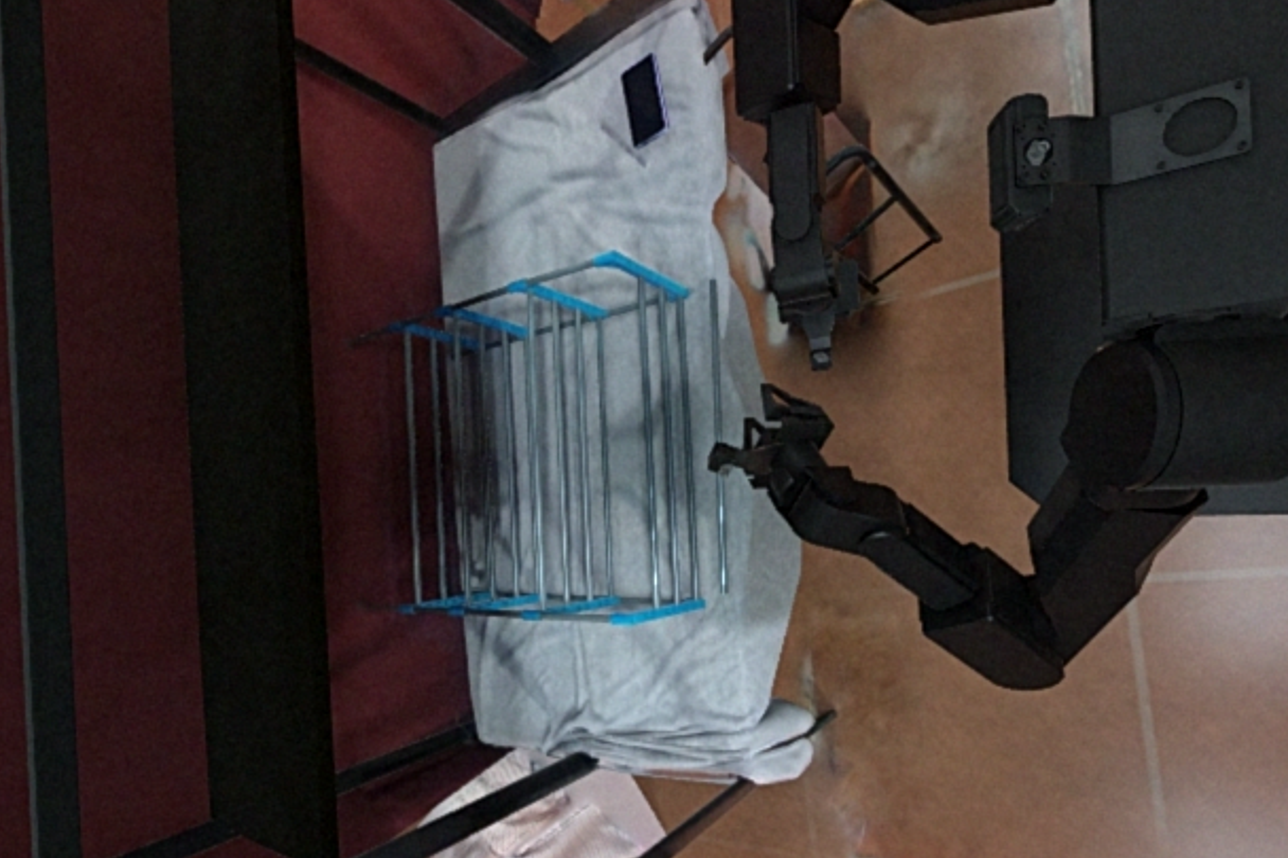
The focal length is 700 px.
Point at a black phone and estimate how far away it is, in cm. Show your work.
Position in the image: (638, 79)
Edge pixels: (637, 60), (651, 141)
Apparent size = sqrt((651 - 637)^2 + (141 - 60)^2) = 82 px
Real size ≈ 16.2 cm
Depth = focal length * real size / apparent size = 700 * 16.2 / 82 = 138.3 cm
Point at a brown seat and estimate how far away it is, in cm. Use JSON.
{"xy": [842, 153], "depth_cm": 113.5}
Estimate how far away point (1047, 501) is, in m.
0.69
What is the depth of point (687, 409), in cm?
126.7
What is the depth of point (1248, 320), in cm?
52.2
